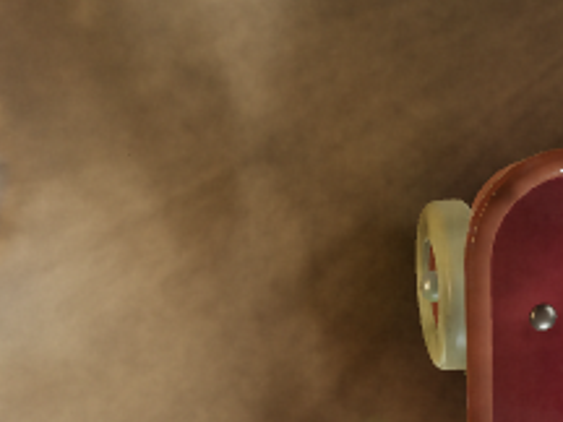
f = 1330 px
Estimate depth: point (327, 332). Give it in inches. Answer in a sentence.

As far as I can tell, point (327, 332) is 7.0 inches from the camera.

Give me the depth of point (170, 319). Give it in inches. Answer in a sentence.

Relative to the camera, point (170, 319) sits at a depth of 6.6 inches.

is the camera less than 10 inches away from point (543, 243)
(Y/N)

Y

How far into the scene is point (63, 368), counting from the camera? Give it in inches. Answer in a sentence.

Point (63, 368) has a depth from the camera of 6.3 inches.

distance from point (327, 332) to point (69, 175)? Give it in inches. Answer in a sentence.

Point (69, 175) lies at a distance from point (327, 332) of about 1.8 inches.

please estimate depth for point (301, 168)
Give it in inches. Answer in a sentence.

From where the picture was taken, point (301, 168) is about 6.7 inches away.

